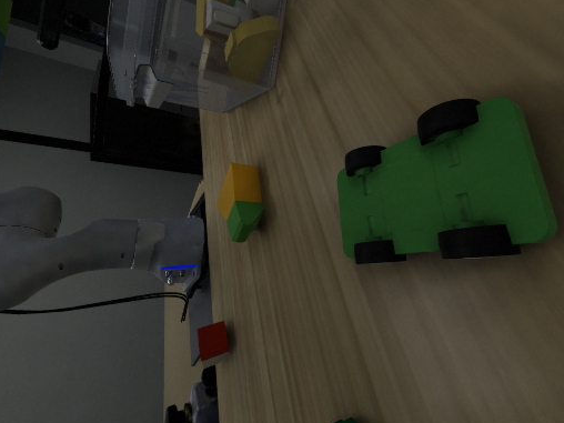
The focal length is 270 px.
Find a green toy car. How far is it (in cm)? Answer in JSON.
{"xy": [494, 168], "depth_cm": 9.5}
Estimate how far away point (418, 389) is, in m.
0.133
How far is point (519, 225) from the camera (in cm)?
8.7
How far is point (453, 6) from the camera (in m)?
0.139
